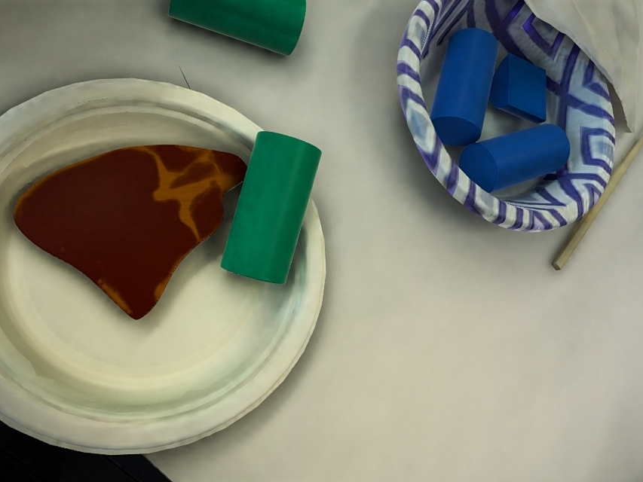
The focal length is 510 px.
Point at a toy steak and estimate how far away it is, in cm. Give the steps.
Pixel: (163, 208)
Edge pixels: (76, 268), (171, 144)
Size in the image = √((171 - 76)² + (268 - 144)²) = 156 px
True size ≈ 6.3 cm
Distance from the camera = focal length · true size / size in the image = 510 · 6.3 / 156 = 20.6 cm
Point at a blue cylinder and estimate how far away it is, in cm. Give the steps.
Pixel: (536, 154)
Edge pixels: (507, 134), (523, 182)
Size in the image = √((523 - 507)² + (182 - 134)²) = 51 px
True size ≈ 2.9 cm
Distance from the camera = focal length · true size / size in the image = 510 · 2.9 / 51 = 29.0 cm
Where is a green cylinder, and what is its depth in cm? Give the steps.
Pixel: (254, 230)
Edge pixels: (251, 277), (291, 136)
Size in the image = √((291 - 251)² + (277 - 136)²) = 147 px
True size ≈ 6.0 cm
Distance from the camera = focal length · true size / size in the image = 510 · 6.0 / 147 = 20.8 cm
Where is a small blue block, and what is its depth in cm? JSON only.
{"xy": [525, 100], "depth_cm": 30.2}
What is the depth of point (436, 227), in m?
0.284
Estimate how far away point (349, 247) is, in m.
0.259
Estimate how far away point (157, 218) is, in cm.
20.9
